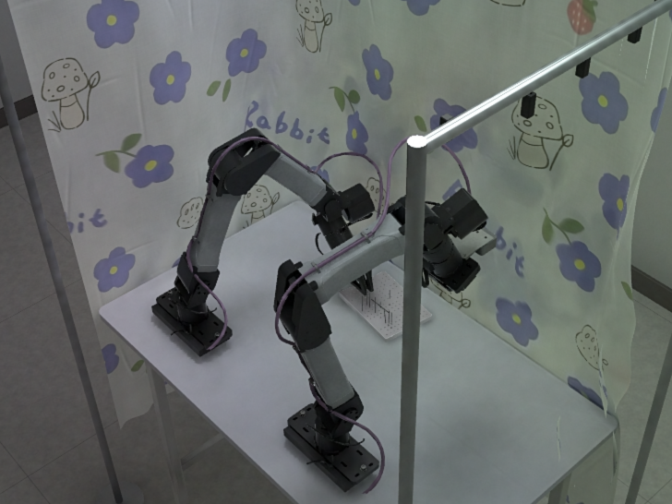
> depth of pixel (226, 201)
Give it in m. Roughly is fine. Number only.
2.1
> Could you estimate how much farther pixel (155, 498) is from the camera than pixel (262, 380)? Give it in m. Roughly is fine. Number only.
0.7
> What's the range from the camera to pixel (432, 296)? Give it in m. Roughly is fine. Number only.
2.3
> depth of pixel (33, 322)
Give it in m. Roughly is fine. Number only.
3.4
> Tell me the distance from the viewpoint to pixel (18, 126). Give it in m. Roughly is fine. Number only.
2.0
